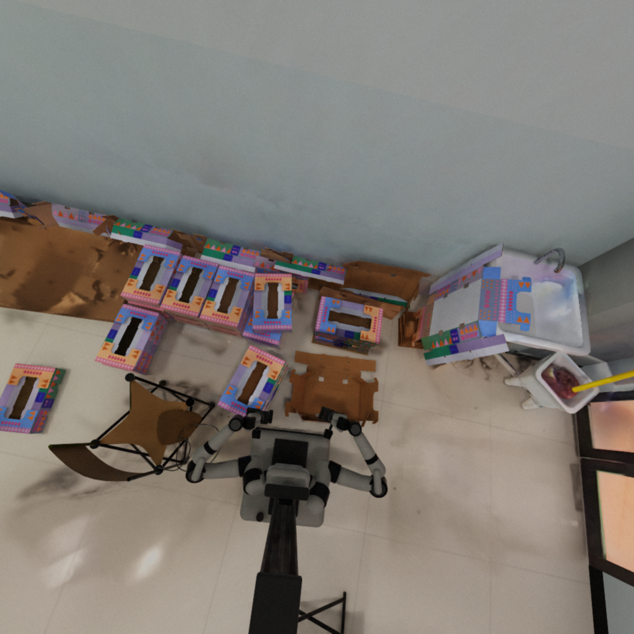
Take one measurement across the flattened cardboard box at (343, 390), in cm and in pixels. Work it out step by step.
Actual span ≈ 54.2 cm
Endpoints: (292, 385), (373, 394)
Span in pixels = √((373 - 292)² + (394 - 385)²) = 81 px
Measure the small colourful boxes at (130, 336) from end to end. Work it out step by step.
Actual span ≈ 39.4 cm
Endpoints: (117, 367), (143, 309)
Span in pixels = √((143 - 117)² + (367 - 309)²) = 64 px
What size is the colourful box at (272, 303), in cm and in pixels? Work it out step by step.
Actual span ≈ 40.5 cm
Endpoints: (272, 273), (272, 333)
Span in pixels = 333 - 273 = 60 px
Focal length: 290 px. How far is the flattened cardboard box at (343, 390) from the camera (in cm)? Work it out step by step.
Distance = focal length × actual span / span in pixels = 290 × 54.2 / 81 = 194.0 cm
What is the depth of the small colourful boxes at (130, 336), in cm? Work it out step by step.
Distance = focal length × actual span / span in pixels = 290 × 39.4 / 64 = 178.5 cm
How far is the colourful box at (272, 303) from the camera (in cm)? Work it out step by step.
Distance = focal length × actual span / span in pixels = 290 × 40.5 / 60 = 195.8 cm
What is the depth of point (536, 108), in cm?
98.1
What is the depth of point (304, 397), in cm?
201.3
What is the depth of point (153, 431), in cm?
160.0
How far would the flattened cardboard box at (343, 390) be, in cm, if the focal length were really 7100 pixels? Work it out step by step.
Distance = focal length × actual span / span in pixels = 7100 × 54.2 / 81 = 4750.9 cm
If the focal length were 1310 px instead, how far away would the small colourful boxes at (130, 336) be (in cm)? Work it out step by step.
Distance = focal length × actual span / span in pixels = 1310 × 39.4 / 64 = 806.5 cm
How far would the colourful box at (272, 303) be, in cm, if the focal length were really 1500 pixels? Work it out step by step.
Distance = focal length × actual span / span in pixels = 1500 × 40.5 / 60 = 1012.5 cm
